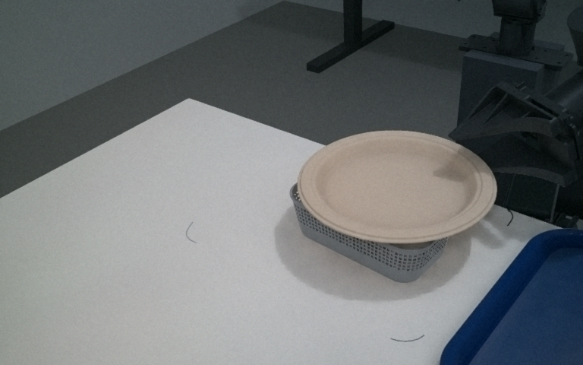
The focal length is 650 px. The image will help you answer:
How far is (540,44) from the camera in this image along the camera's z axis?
124.9 cm

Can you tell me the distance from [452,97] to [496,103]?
1.997 metres

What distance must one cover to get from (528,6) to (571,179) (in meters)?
0.499

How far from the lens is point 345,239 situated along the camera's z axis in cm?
74.3

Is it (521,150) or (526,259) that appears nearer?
(526,259)

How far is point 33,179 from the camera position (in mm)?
2354

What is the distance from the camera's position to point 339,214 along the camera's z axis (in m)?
0.708

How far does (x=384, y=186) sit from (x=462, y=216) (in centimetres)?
11.5

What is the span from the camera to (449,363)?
1.985 ft

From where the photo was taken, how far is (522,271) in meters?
0.708

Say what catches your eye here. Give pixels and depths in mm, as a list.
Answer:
- beige plate (387, 172): 798 mm

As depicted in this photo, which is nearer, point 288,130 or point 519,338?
point 519,338

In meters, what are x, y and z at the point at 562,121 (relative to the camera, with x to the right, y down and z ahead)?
(0.287, -0.065, 0.693)

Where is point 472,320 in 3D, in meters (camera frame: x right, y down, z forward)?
(0.179, 0.136, 0.647)

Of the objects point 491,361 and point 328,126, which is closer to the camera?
point 491,361

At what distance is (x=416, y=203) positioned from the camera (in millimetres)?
743

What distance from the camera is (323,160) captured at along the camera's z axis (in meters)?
0.799

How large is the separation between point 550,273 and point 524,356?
5.09 inches
